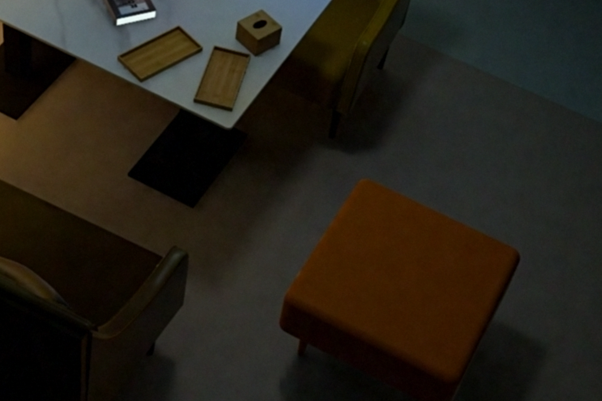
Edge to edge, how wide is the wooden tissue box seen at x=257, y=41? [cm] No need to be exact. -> Roughly 15 centimeters
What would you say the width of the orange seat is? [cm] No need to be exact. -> Roughly 63 centimeters
